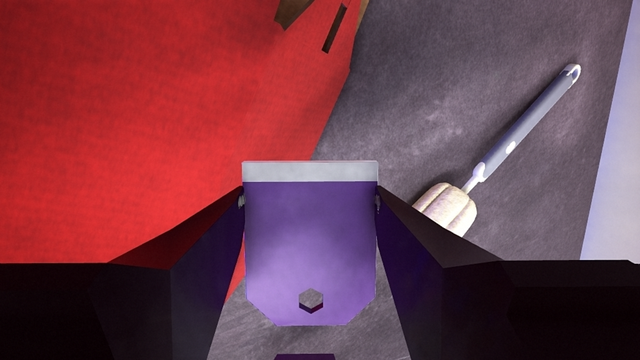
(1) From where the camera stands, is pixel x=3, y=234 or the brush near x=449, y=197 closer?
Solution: Pixel x=3, y=234.
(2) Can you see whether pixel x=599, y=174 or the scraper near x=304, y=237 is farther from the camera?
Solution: Pixel x=599, y=174.
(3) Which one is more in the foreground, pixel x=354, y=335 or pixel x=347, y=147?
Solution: Pixel x=347, y=147.
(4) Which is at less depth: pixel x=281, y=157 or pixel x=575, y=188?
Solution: Pixel x=281, y=157.
